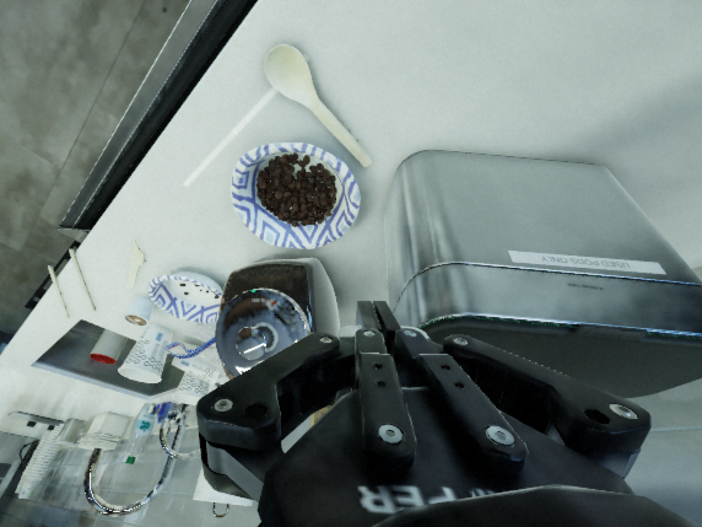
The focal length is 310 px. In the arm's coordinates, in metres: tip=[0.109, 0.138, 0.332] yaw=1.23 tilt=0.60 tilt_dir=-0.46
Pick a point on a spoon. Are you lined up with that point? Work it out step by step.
Spoon: pixel (280, 74)
Going straight down, the gripper lands at: (366, 115)
Error right in the picture ≈ -0.085 m
Error up in the picture ≈ 0.033 m
Picture right, in the arm's axes = (cos(yaw), sin(yaw)) = (cos(1.23), sin(1.23)) = (0.334, 0.942)
Picture up, in the arm's axes = (-sin(yaw), cos(yaw)) = (-0.942, 0.334)
Move = error right · picture right + error up · picture up = -0.085 · (0.334, 0.942) + 0.033 · (-0.942, 0.334) = (-0.059, -0.069) m
Goal = tip + move = (0.109, 0.138) + (-0.059, -0.069) = (0.050, 0.069) m
Length of the move = √((-0.059)² + (-0.069)²) = 0.091 m
Lined up (within 0.02 m)? 0.091 ≥ 0.02, so no
